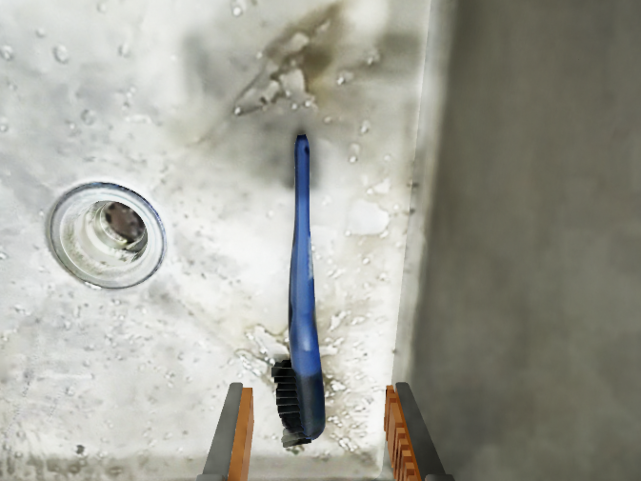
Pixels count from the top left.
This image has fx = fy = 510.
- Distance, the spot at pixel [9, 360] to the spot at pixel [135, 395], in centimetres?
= 10.8
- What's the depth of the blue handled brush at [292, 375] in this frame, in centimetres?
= 41.2
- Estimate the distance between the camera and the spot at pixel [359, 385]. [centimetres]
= 44.1
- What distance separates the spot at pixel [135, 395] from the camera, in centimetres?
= 43.8
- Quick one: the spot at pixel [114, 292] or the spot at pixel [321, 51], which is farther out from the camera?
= spot at pixel [114, 292]
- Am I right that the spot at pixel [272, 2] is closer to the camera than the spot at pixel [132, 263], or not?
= yes
